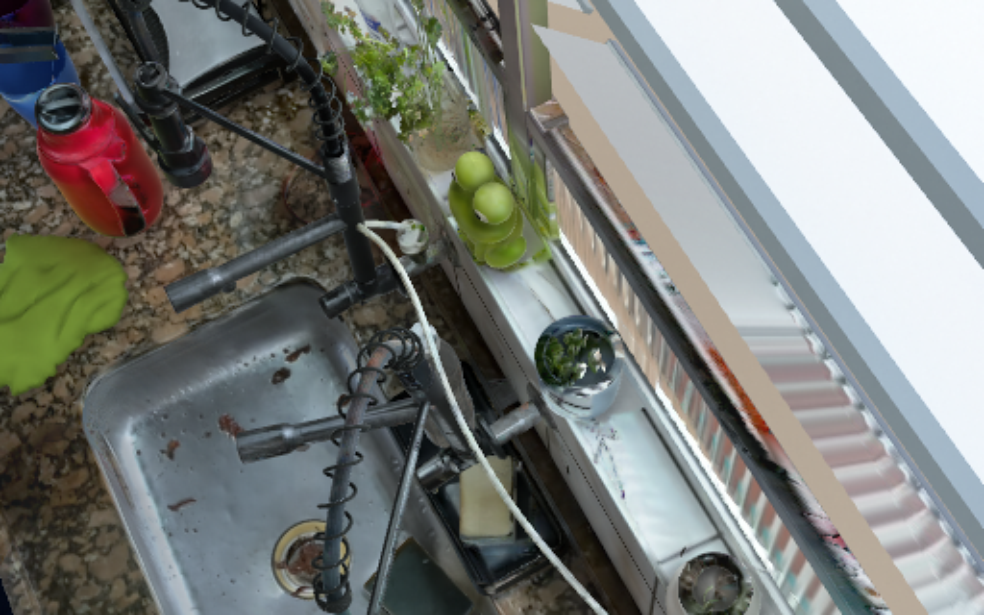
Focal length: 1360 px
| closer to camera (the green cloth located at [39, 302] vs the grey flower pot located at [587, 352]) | grey flower pot |
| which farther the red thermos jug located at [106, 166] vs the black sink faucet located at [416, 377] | red thermos jug |
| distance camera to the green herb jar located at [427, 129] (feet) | 4 |
